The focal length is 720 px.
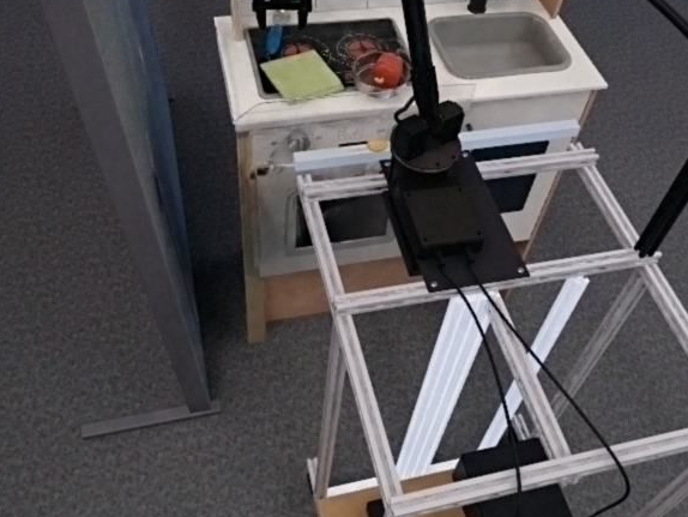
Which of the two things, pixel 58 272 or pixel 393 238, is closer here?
pixel 393 238

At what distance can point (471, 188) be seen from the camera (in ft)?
3.368

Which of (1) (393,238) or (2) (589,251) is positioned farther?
(2) (589,251)

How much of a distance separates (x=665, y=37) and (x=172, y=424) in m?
2.169

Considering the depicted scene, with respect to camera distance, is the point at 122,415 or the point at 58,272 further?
the point at 58,272

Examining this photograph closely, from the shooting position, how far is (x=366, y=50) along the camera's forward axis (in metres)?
1.258

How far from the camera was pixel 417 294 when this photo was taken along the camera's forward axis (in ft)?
2.987

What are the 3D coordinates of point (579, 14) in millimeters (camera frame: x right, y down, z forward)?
(869, -897, 2615)

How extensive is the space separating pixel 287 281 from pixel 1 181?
0.864 metres

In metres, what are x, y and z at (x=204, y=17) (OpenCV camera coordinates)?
(-0.468, -0.809, 2.424)

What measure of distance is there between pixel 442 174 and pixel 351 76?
1.044 feet

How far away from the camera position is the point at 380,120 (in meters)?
1.210

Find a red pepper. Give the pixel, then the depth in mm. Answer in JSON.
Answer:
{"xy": [380, 73], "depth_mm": 1164}

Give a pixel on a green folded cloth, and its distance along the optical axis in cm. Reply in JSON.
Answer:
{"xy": [305, 67], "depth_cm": 120.7}

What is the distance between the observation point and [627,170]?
2.120 m

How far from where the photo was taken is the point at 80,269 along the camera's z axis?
1.763m

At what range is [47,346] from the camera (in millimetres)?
1631

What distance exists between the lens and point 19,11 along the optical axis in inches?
93.11

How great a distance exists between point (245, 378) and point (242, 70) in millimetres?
711
